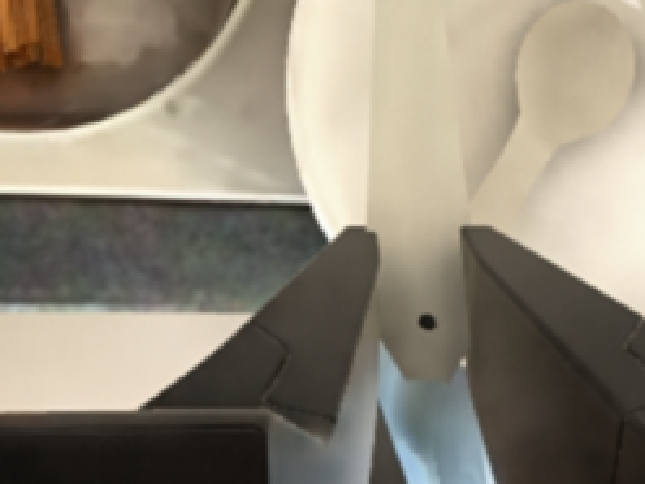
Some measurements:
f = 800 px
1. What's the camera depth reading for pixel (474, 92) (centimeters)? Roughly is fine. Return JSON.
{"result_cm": 24}
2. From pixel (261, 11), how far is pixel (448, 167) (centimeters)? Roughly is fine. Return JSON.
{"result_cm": 20}
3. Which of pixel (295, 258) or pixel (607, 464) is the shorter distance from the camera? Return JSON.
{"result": "pixel (607, 464)"}
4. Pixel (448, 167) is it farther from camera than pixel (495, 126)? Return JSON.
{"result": false}
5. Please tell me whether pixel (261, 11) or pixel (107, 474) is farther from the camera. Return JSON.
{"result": "pixel (261, 11)"}
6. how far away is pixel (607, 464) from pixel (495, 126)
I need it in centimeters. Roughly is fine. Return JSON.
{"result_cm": 19}
